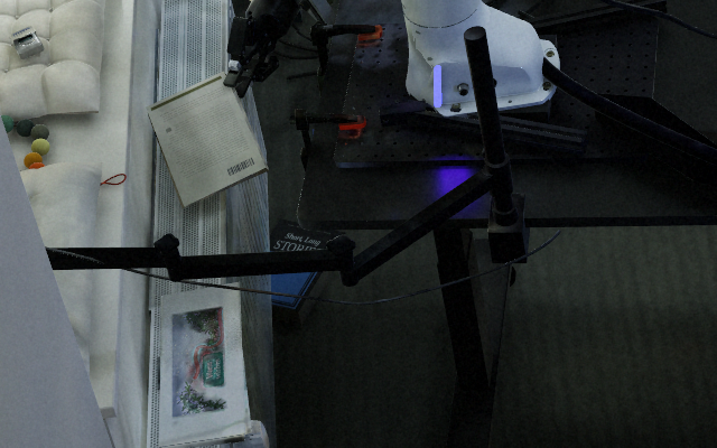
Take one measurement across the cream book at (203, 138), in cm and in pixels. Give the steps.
Physical size ≈ 14.4 cm
Edge pixels: (163, 156), (248, 120)
Apparent size = √((248 − 163)² + (156 − 120)²) = 92 px
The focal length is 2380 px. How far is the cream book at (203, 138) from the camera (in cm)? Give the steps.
Depth = focal length × physical size ÷ apparent size = 2380 × 14.4 ÷ 92 = 372.5 cm
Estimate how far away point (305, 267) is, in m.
3.12
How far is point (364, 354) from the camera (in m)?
4.18
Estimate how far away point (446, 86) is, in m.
3.40
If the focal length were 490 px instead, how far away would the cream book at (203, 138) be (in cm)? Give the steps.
Depth = focal length × physical size ÷ apparent size = 490 × 14.4 ÷ 92 = 76.7 cm
